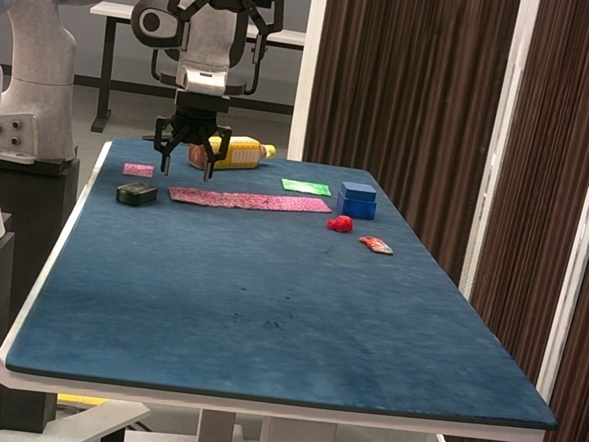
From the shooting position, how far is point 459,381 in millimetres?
1017

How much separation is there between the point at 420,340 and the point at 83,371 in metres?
0.438

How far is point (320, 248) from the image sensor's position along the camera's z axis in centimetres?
142.6

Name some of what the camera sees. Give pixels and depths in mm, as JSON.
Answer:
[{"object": "green packet", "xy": [302, 186], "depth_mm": 1795}, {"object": "red wrapped snack", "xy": [378, 242], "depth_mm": 1471}, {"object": "playing card", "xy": [189, 192], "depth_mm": 1607}, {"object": "blue block", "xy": [359, 195], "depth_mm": 1629}]

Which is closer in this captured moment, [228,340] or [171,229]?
[228,340]

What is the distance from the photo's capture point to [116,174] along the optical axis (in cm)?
166.9

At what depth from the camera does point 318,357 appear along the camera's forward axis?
1.019m

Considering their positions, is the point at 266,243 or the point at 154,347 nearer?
the point at 154,347

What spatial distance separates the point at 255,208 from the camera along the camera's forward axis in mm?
1583

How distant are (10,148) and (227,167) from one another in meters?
0.450

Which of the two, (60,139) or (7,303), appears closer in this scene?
(7,303)

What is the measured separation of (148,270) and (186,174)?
572mm

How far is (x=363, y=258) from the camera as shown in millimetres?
1413

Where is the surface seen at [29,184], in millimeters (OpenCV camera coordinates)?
(-488, -67, 1615)

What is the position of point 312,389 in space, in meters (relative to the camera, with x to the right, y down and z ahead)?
(0.019, 0.180, 0.939)

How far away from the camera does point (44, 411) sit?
5.747ft

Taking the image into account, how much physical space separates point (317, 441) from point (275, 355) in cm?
12.0

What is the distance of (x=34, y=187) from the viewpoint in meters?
1.617
